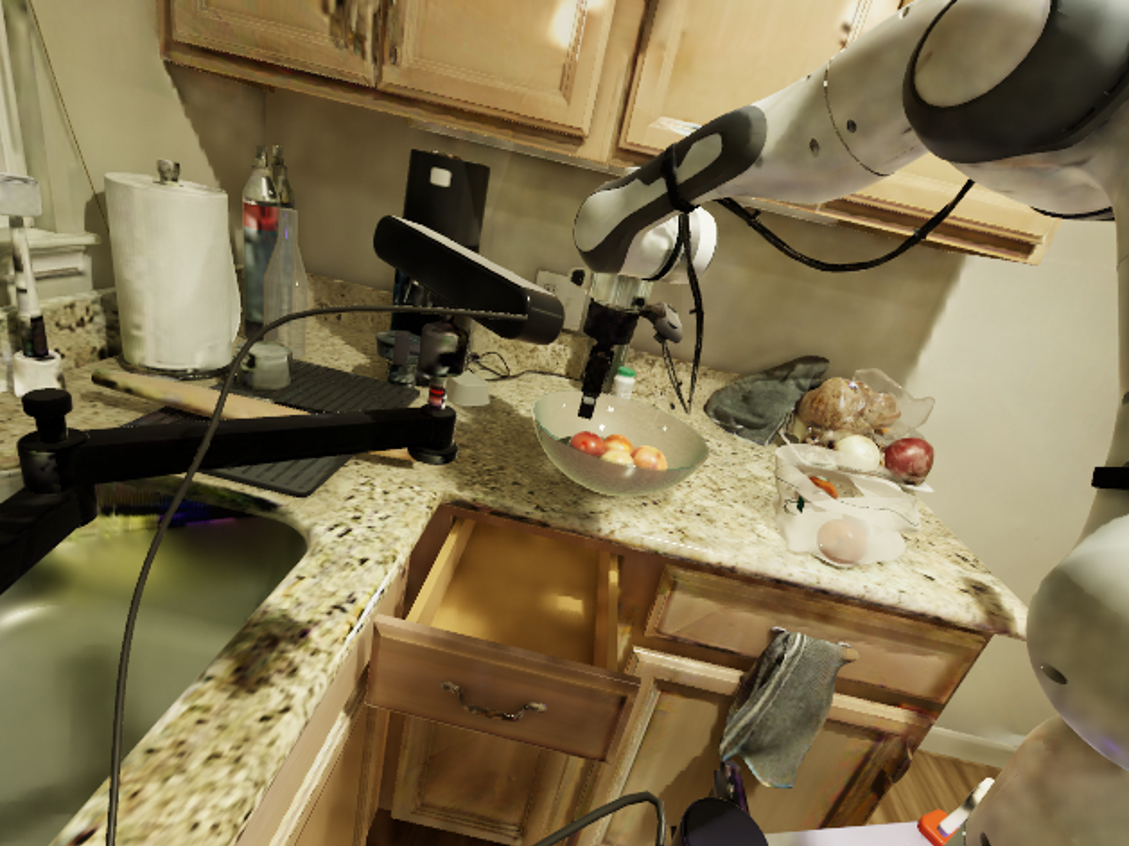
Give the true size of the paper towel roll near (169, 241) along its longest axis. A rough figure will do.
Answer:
29 centimetres.
